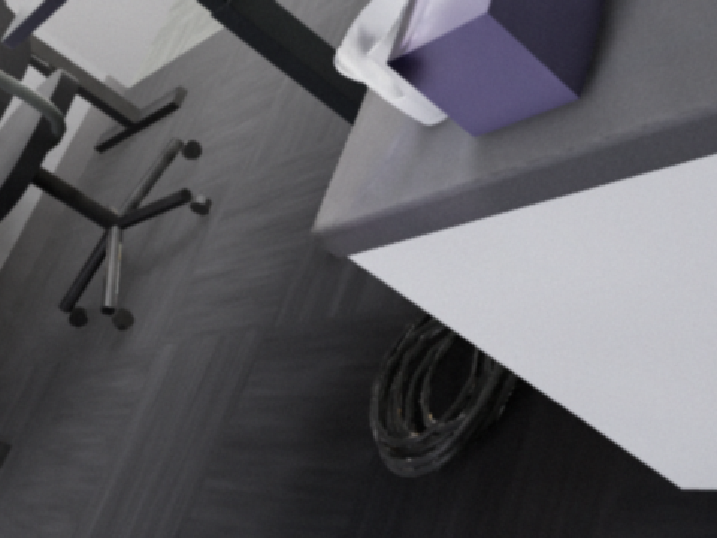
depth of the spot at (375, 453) Approximately 1.65 metres.
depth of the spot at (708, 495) Approximately 1.15 metres.
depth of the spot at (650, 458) Approximately 1.09 metres.
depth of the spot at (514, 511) Approximately 1.36 metres.
